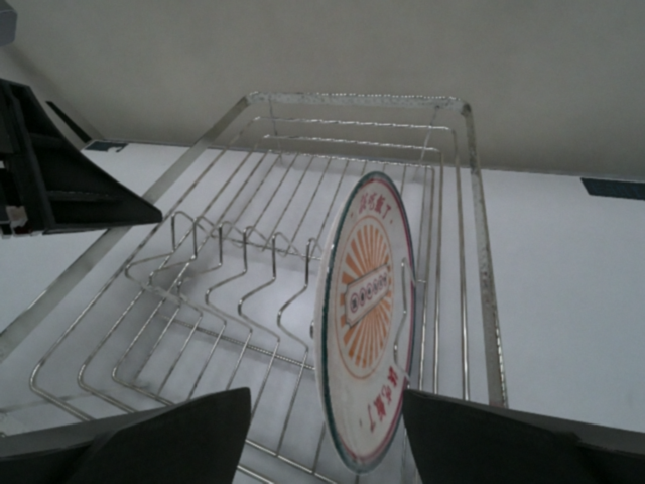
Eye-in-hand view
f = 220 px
The camera is separated from the point at [348, 309] by 0.129 m.
The camera is separated from the silver wire dish rack near [9, 422] by 0.126 m.
The camera is separated from the point at [450, 388] by 0.200 m.
The camera is separated from the point at [444, 206] by 0.319 m.
The camera is separated from the point at [110, 405] by 0.220 m.
The camera is separated from the point at [293, 204] by 0.352 m.
